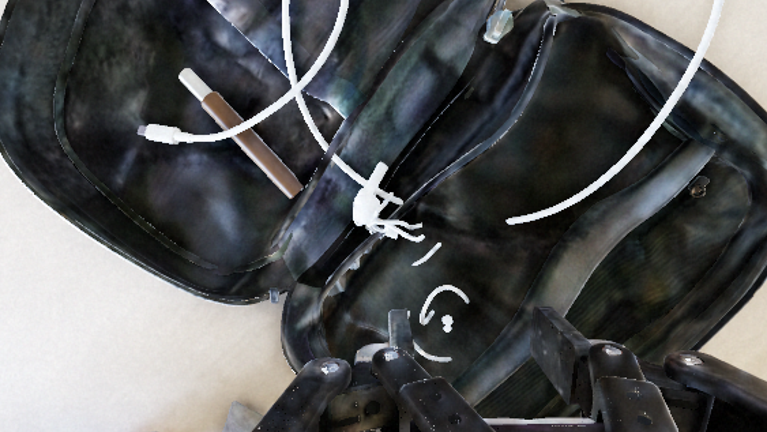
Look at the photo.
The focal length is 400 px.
the white charging cable located at (170,135) left/right of gripper: left
the slim brown stick located at (288,184) offset left or right of the gripper: left by 3 inches
gripper-frame in-plane TCP move to pixel (303,247): left by 3 inches / up by 1 inch
fingertip distance (the white tangled strands located at (372,207)): 3 inches
wrist frame vert delta from the gripper's centerline to the white charging cable located at (170,135): up by 3 inches
the slim brown stick located at (288,184) vertical displacement from end effector boresight, wrist camera: up by 2 inches
